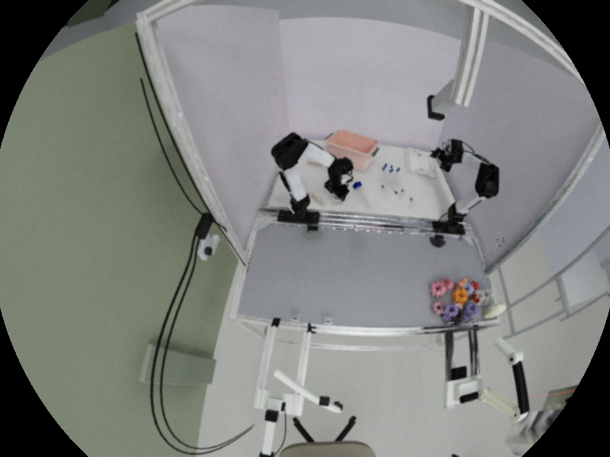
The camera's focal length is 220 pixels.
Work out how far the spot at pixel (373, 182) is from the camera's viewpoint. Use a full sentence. The distance from the camera to the spot at pixel (373, 182) comes out to 121.8 centimetres.
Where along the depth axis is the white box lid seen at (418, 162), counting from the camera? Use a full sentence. From the lens, the white box lid seen at (418, 162) is about 133.5 centimetres away.
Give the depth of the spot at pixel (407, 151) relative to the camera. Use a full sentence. Seen from the camera, the spot at pixel (407, 151) lies at a depth of 142.3 centimetres.
